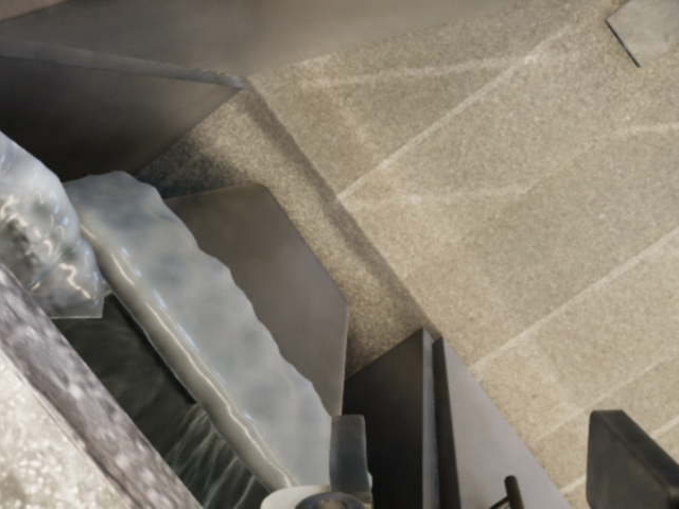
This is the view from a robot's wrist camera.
From the viewpoint of this photo, the point at (487, 487) is 28.8 inches away.
From the viewpoint of this photo, the point at (397, 371) is 39.0 inches away.
From the viewpoint of this photo, the point at (85, 423) is 9.8 inches away.
From the viewpoint of this photo, the point at (245, 23) is 23.7 inches away.
From the viewpoint of this photo, the point at (285, 393) is 20.5 inches away.
From the viewpoint of this photo, the point at (282, 121) is 42.4 inches away.
